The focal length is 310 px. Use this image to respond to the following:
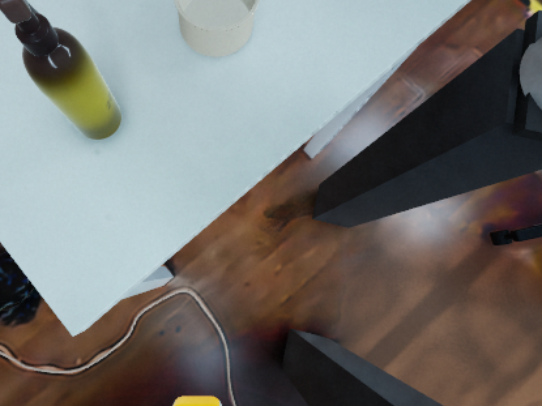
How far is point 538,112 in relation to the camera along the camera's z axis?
476 millimetres

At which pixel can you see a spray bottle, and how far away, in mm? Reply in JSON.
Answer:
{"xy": [58, 58], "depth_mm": 240}

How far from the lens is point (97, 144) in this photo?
0.358 meters

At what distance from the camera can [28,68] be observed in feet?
0.786

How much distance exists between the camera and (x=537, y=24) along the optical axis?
50.7cm

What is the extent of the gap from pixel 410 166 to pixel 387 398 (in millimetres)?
419

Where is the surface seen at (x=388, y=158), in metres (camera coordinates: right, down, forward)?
(0.230, -0.091, 0.768)

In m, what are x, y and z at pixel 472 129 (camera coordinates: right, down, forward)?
(0.272, -0.102, 0.541)

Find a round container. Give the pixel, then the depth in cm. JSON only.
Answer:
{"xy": [216, 15], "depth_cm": 43.1}

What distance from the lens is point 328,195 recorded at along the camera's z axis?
1.107m

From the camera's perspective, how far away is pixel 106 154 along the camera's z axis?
35.7 cm

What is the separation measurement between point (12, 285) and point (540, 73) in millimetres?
1320

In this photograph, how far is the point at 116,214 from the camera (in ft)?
1.129

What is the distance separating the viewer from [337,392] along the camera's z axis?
2.190 ft
